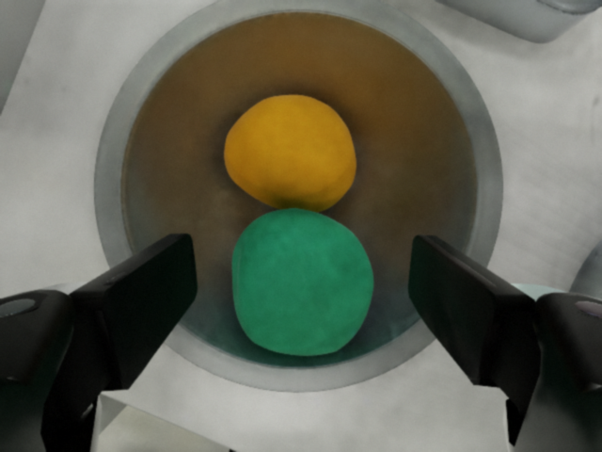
**Question:** How far is the spot at pixel (207, 78) displaced sideways from the gripper fingers, in centimetres?
**Answer:** Close to 4.3cm left.

**Question:** What left-right shift would put the TCP in line with the spot at pixel (94, 8), in centimetres?
**Answer:** 8.3cm left or so.

**Question:** The spot at pixel (354, 266), relative to the gripper: left side or right side?
**Answer:** Easy: right.

**Question:** wrist camera vertical offset from the tool axis to the yellow-orange toy at (300, 145)
(Unit: centimetres)
**Answer:** About 3.8cm up.

